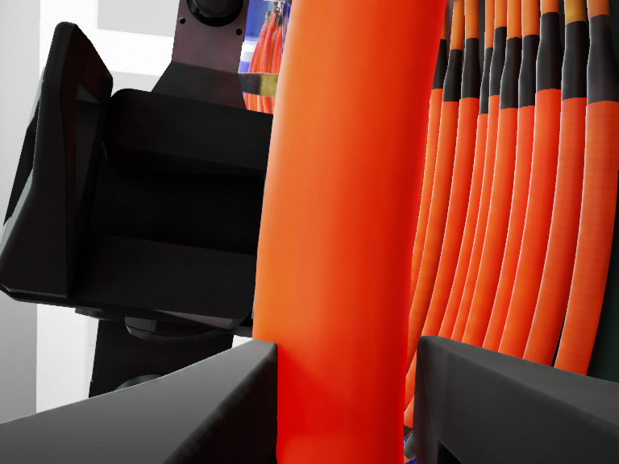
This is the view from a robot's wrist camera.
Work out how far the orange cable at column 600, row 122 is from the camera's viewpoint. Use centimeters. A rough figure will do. 38 centimeters.
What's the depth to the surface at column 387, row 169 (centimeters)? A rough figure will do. 7 centimeters.
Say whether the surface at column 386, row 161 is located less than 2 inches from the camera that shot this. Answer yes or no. No.
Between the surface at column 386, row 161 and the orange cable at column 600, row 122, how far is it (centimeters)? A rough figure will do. 36 centimeters.
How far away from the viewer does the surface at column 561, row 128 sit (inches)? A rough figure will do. 16 inches.
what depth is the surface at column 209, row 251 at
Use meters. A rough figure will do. 0.19 meters.
